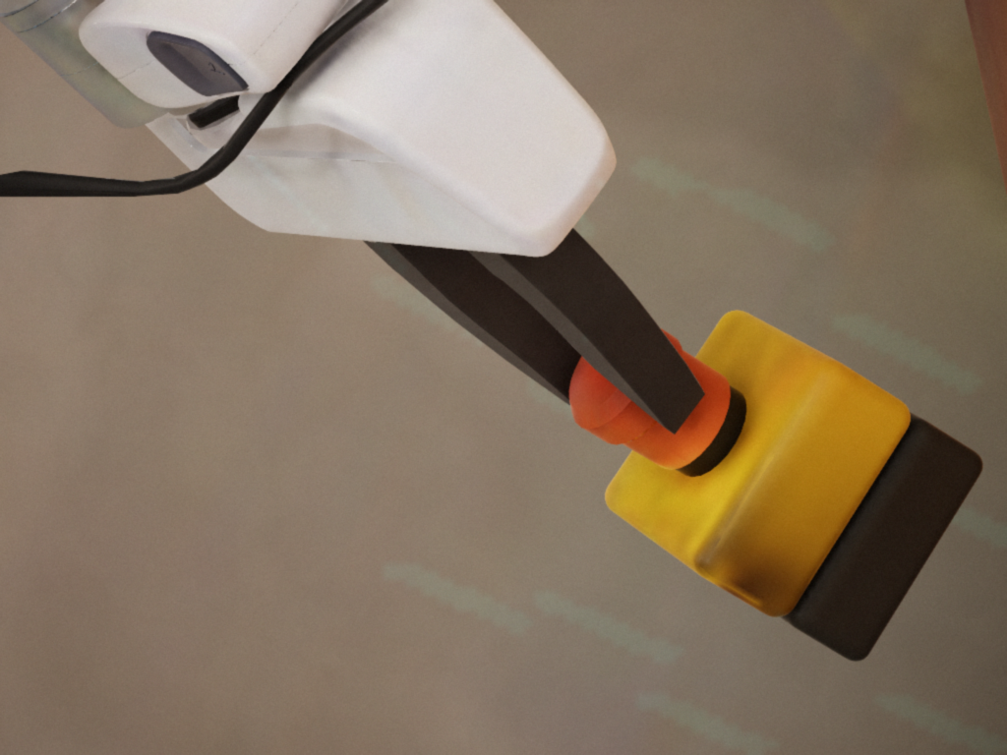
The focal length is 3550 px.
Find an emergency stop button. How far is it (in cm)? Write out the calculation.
Location: (772, 462)
Endpoints: (687, 566), (820, 351)
Size in pixels = √((820 - 687)² + (566 - 351)²) = 253 px
Physical size ≈ 7.2 cm
Distance = focal length × physical size / size in pixels = 3550 × 7.2 / 253 = 101.0 cm
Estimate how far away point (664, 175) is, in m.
1.43
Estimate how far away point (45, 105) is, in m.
1.39
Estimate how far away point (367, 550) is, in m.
1.53
